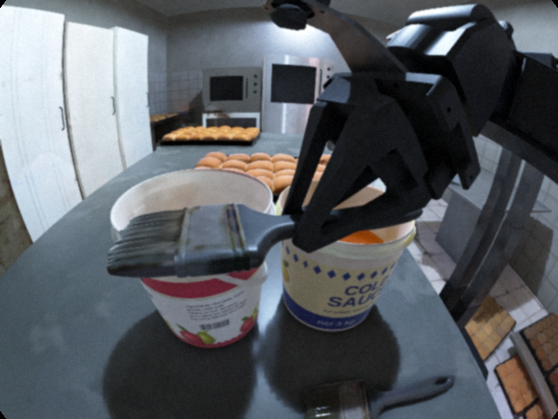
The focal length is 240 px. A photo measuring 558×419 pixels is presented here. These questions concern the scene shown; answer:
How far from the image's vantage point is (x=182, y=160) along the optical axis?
98.7 cm

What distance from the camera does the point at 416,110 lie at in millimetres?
96

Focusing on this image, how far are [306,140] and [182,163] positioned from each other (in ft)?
3.031

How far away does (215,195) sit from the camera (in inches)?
13.06

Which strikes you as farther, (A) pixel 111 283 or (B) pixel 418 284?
(B) pixel 418 284

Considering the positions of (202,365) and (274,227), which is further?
(202,365)

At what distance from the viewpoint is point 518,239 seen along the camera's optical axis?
0.423 meters

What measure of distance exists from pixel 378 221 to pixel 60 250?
2.089 ft

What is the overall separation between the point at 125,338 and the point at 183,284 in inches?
7.52

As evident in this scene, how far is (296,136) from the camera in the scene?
1.528 meters

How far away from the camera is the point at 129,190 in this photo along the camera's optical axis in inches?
9.73

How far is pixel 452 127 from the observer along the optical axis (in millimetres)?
74

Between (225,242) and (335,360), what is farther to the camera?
(335,360)

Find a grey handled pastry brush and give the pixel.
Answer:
(353, 407)

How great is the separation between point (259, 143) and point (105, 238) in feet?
3.259

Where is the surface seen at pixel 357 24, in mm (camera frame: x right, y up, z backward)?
(35, 84, -80)

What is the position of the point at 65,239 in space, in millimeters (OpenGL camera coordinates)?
(-540, -76, -425)

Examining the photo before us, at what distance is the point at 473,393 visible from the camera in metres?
0.172
